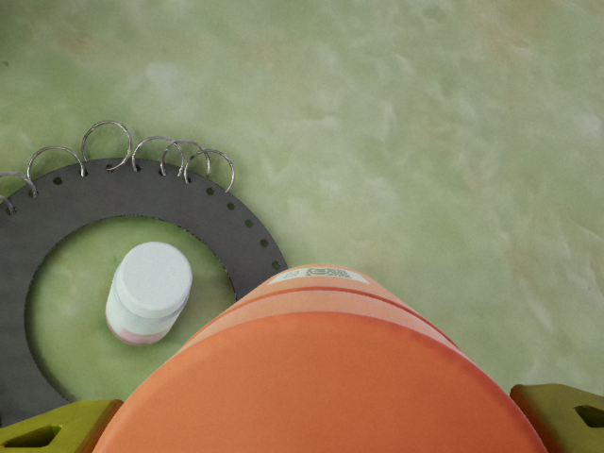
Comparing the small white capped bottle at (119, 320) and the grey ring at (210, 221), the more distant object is the grey ring.
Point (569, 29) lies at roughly 45.0 centimetres from the camera.
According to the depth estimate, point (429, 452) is 6.5 centimetres from the camera.
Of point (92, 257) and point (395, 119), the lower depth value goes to point (92, 257).
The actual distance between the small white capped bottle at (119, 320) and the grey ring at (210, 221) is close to 6.8 centimetres.
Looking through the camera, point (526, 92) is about 41.7 centimetres away.
